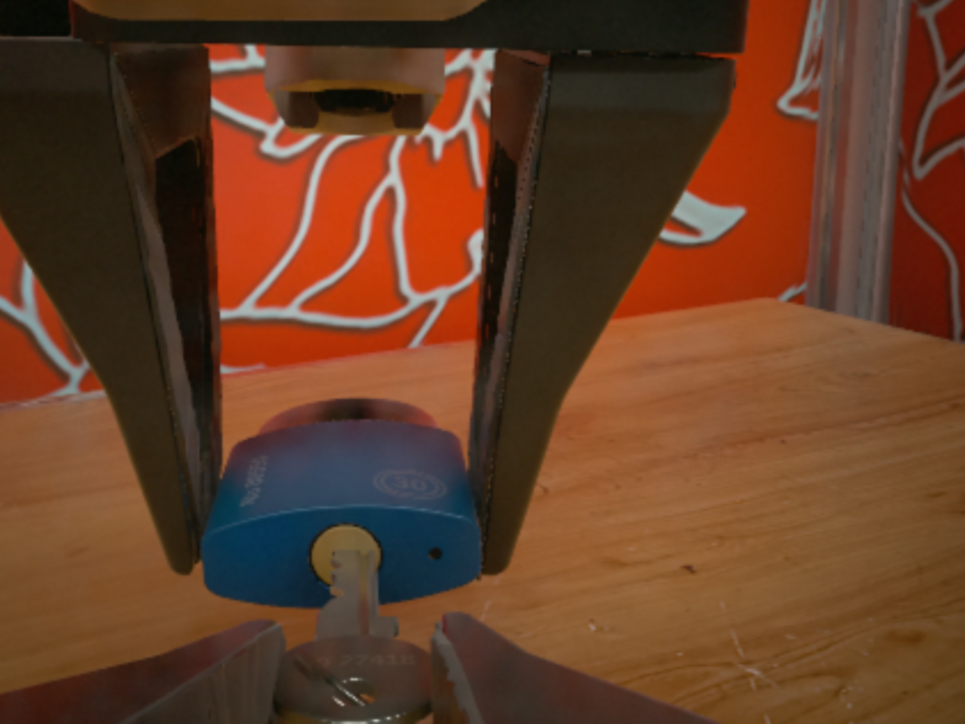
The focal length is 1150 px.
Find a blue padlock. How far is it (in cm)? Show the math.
Position in the image: (331, 491)
Opposite edges: (210, 511), (472, 494)
Size in the image = √((472 - 210)² + (511 - 494)²) = 263 px
Actual size ≈ 3.6 cm
Depth = focal length × actual size / size in the image = 1150 × 3.6 / 263 = 15.7 cm
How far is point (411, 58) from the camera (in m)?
0.220
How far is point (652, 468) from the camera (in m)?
0.421
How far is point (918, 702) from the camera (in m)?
0.268
